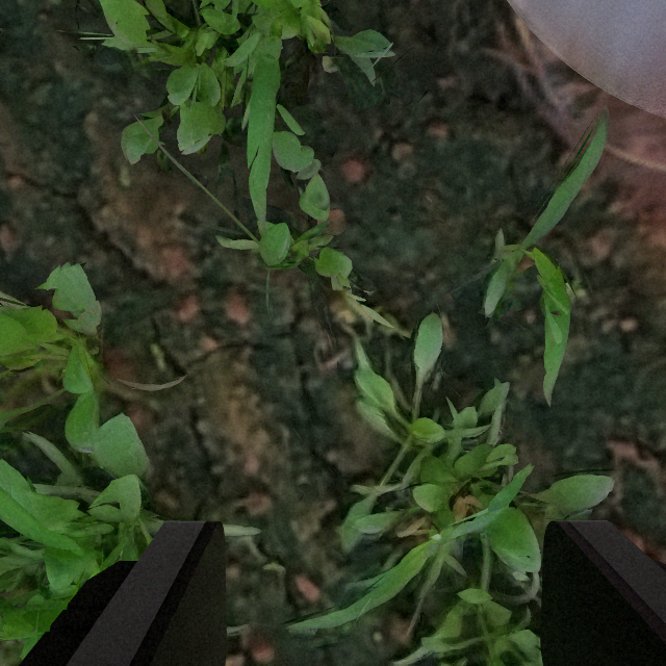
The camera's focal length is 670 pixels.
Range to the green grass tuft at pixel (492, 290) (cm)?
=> 28.7 cm, roughly.
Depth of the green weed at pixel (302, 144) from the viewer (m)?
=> I'd say 0.310 m.
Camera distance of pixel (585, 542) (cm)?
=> Maybe 7.6 cm.
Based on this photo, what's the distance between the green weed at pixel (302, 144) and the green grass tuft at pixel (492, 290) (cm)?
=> I'd say 11.0 cm.
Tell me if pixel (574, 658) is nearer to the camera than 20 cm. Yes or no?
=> yes
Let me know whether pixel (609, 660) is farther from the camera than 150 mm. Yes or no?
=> no
